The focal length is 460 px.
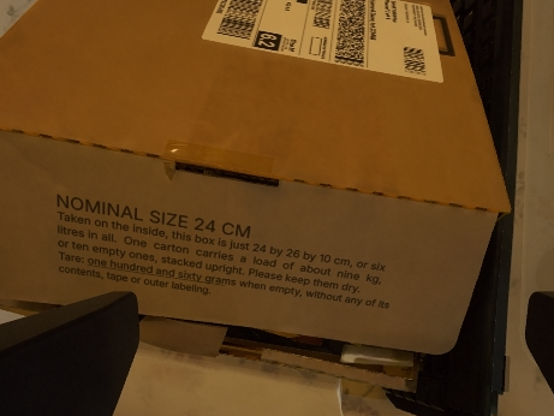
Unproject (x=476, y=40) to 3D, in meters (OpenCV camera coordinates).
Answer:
(0.151, -0.127, 0.346)

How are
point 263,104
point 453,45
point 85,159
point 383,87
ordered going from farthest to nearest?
point 453,45, point 383,87, point 263,104, point 85,159

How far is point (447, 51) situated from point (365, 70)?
0.224 feet

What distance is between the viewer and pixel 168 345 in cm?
26.7

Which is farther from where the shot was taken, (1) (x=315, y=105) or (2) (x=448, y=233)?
(1) (x=315, y=105)

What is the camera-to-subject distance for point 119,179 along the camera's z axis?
22.7 centimetres

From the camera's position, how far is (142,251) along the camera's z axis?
24.2cm

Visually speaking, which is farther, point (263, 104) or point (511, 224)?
point (511, 224)

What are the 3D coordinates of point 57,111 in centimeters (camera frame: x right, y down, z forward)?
(-10.7, -4.7, 23.1)

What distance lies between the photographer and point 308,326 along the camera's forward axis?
0.258m

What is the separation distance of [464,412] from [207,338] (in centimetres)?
15.5

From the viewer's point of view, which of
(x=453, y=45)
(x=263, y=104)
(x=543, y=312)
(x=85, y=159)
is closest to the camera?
(x=543, y=312)

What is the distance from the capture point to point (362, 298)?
0.247 metres

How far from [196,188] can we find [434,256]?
124 millimetres

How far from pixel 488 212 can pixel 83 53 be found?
230mm

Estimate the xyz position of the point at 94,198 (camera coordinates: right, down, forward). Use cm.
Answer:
(-8.9, -0.4, 23.1)

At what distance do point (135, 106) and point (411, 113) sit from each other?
15.0 cm

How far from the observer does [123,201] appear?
0.231m

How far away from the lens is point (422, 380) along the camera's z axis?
307 mm

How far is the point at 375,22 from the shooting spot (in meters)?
0.323

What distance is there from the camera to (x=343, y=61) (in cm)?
28.6

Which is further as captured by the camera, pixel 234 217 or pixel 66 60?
pixel 66 60

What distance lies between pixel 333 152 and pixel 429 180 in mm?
50
